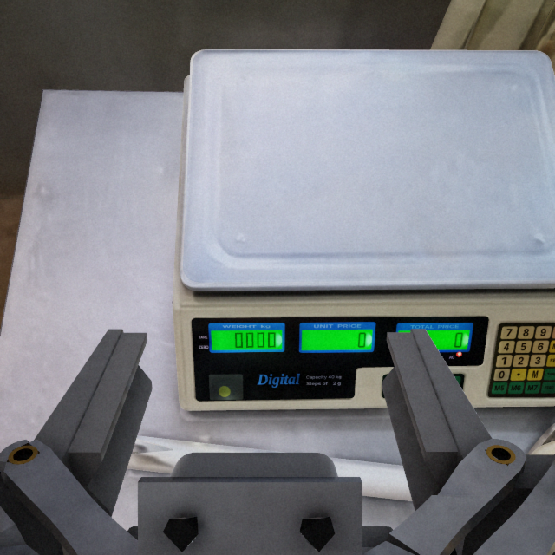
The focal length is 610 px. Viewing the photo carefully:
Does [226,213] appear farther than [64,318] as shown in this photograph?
No

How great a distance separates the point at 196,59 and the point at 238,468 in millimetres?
528

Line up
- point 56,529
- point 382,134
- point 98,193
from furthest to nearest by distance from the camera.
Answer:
1. point 98,193
2. point 382,134
3. point 56,529

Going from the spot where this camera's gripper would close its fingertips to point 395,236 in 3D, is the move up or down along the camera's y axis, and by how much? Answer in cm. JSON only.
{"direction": "up", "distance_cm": 5.5}

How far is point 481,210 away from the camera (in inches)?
19.80

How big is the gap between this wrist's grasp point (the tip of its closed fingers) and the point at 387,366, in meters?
0.32

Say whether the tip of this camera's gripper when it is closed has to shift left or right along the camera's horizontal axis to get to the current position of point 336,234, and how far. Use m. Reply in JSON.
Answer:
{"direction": "right", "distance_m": 0.050}

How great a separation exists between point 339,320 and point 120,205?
268 millimetres

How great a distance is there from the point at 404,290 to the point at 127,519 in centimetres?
29.6

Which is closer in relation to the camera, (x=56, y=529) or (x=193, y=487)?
(x=193, y=487)

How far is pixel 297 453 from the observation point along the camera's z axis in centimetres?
9.0

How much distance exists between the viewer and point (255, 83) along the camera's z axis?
1.804 ft

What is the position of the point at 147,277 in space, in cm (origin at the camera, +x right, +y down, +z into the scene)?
(-12.5, 0.0, 59.2)

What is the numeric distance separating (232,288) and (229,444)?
147mm

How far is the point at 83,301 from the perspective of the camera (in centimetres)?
58.1

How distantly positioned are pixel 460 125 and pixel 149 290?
0.32m

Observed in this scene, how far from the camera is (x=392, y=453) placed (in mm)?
533

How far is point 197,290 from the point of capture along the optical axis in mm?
479

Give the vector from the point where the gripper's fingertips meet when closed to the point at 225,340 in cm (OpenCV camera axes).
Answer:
(-3.9, 2.9, 29.1)

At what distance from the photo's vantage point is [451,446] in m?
0.14

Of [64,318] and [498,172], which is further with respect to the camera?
[64,318]

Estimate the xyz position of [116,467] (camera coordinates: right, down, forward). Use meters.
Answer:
(-0.042, 0.050, 0.160)

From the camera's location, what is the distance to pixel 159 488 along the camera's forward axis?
2.90 inches

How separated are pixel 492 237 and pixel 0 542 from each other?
45.0cm

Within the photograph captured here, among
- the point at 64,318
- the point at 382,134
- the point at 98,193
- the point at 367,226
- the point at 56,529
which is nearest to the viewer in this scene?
the point at 56,529

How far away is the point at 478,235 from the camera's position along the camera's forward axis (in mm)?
494

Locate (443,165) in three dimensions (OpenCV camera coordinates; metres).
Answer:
(0.141, -0.095, 0.519)
